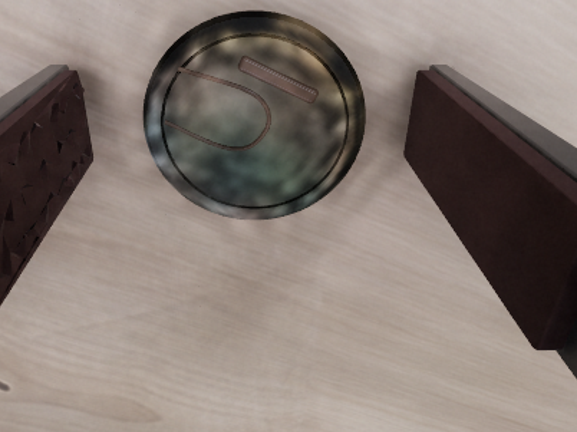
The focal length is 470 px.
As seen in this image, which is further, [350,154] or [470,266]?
[470,266]

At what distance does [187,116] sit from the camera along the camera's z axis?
0.099 meters

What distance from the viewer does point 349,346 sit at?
0.471 ft

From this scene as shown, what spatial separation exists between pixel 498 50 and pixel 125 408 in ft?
0.474

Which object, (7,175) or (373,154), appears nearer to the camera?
(7,175)

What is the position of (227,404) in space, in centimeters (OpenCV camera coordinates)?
(-1.9, 5.9, 15.4)

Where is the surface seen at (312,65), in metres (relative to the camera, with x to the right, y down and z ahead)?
(0.005, -0.031, 0.095)

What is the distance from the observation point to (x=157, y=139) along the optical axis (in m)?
0.101

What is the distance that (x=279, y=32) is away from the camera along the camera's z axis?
91mm

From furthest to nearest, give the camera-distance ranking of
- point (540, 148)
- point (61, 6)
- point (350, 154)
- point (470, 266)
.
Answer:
1. point (470, 266)
2. point (350, 154)
3. point (61, 6)
4. point (540, 148)

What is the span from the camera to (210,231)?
11.8 centimetres

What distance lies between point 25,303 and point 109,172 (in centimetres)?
4.8

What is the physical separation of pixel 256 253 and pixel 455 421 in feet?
0.322

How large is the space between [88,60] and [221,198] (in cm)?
4.1

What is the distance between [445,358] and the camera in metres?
0.149

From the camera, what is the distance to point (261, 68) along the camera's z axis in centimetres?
9.4

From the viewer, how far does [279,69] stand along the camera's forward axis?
95 millimetres
